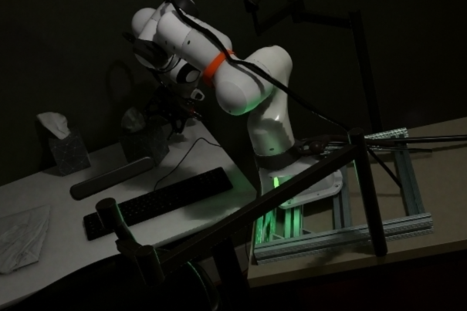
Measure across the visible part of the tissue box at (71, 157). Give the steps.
Actual size ~ 12.7 cm
Edges: (64, 138), (76, 171)
Size in pixels = sqrt((76 - 64)**2 + (171 - 138)**2) = 35 px
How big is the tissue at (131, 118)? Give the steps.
Actual size ~ 7.7 cm
Edges: (128, 109), (135, 131)
Size in pixels = sqrt((135 - 128)**2 + (131 - 109)**2) = 23 px
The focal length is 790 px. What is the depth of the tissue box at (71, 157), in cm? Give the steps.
Depth = focal length * actual size / size in pixels = 790 * 12.7 / 35 = 286.7 cm
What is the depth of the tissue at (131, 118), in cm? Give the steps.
Depth = focal length * actual size / size in pixels = 790 * 7.7 / 23 = 264.5 cm
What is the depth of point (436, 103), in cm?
321.7
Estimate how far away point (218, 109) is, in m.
2.957
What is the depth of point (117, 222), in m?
1.535
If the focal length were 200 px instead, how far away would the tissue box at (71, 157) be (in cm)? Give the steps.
Depth = focal length * actual size / size in pixels = 200 * 12.7 / 35 = 72.6 cm
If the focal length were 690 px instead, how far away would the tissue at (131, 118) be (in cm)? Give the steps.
Depth = focal length * actual size / size in pixels = 690 * 7.7 / 23 = 231.0 cm
